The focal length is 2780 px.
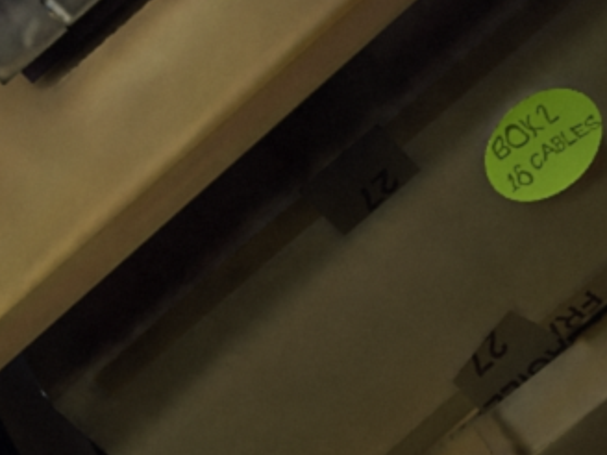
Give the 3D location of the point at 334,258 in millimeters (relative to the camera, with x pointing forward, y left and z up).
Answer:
(1364, -15, -15)

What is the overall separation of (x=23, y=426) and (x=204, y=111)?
492 millimetres

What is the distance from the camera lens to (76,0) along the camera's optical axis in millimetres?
1270

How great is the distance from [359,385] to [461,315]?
0.206 ft

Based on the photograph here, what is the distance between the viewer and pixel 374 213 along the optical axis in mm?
1359

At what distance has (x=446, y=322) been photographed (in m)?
1.414

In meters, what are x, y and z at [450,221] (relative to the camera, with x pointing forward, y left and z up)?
(1.379, -0.073, 0.003)

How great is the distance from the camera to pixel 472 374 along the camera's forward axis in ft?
4.718

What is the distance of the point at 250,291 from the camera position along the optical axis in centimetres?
135.5

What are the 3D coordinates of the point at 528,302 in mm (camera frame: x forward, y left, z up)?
(1427, -115, -38)

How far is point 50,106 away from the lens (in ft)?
4.262

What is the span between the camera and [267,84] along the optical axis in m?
1.218

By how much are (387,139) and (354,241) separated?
58 mm

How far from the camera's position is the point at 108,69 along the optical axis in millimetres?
1290

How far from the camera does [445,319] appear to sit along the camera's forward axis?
55.58 inches
